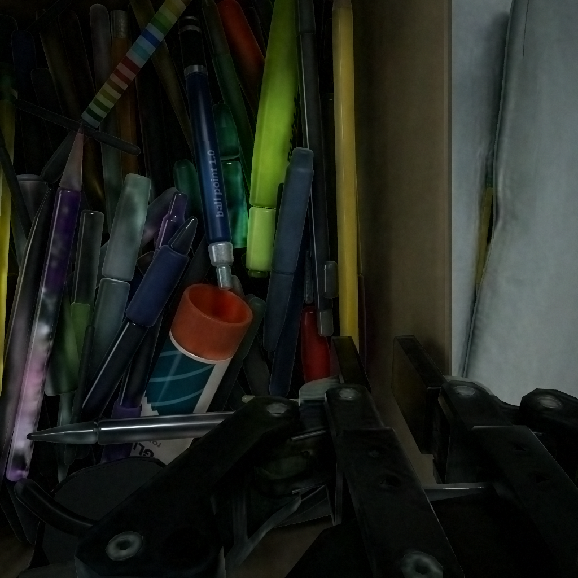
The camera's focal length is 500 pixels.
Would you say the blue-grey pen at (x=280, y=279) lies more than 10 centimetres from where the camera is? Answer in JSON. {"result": true}
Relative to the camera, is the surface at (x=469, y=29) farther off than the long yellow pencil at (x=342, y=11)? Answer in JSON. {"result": true}
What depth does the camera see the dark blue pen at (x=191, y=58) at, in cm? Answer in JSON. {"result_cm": 19.0}
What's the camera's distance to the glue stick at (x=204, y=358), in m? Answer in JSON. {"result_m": 0.181}
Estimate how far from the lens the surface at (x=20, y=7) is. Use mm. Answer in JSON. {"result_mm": 203}
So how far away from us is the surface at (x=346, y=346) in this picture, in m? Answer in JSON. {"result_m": 0.158}
